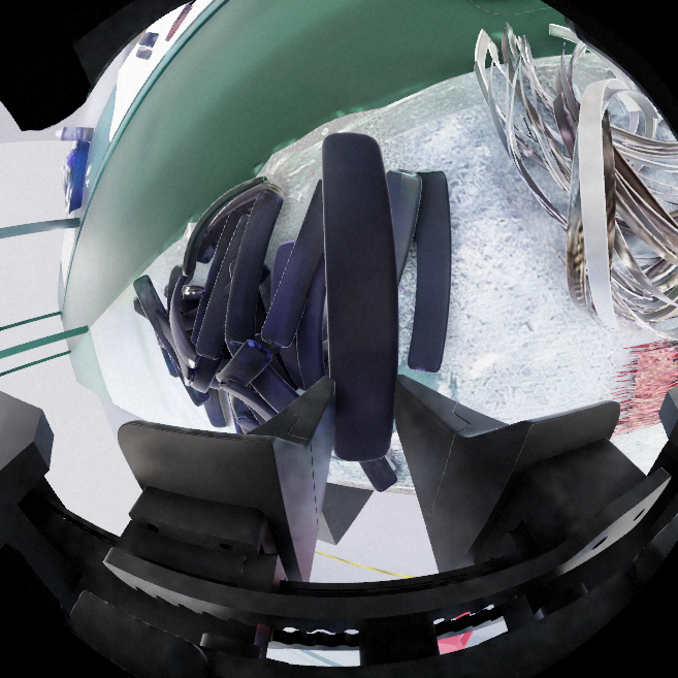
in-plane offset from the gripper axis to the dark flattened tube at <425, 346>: 5.3 centimeters right; 1.4 centimeters down
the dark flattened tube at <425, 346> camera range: 19.1 centimeters
